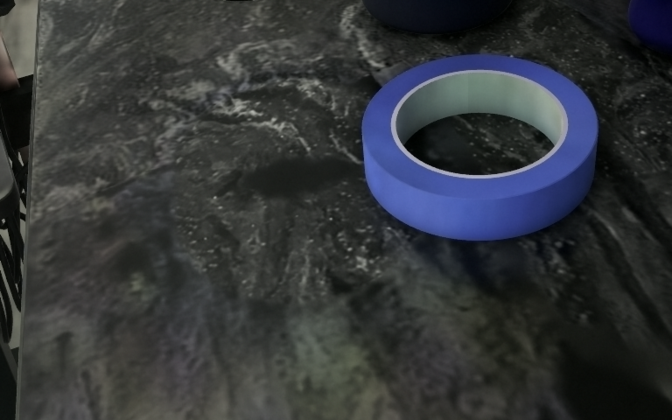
### is the spot at column 577, row 417 more distant from the lens than the blue tape roll @ column 425, row 211
Answer yes or no.
No

### the spot at column 318, row 225 vs the spot at column 322, row 74, which is further away
spot at column 322, row 74

### I want to know how far the spot at column 471, row 50 is from the camera. (Unit: mm)
618

### Determine the distance from the spot at column 322, row 74 to the blue tape roll @ column 425, row 211. (Unit: mm)
135

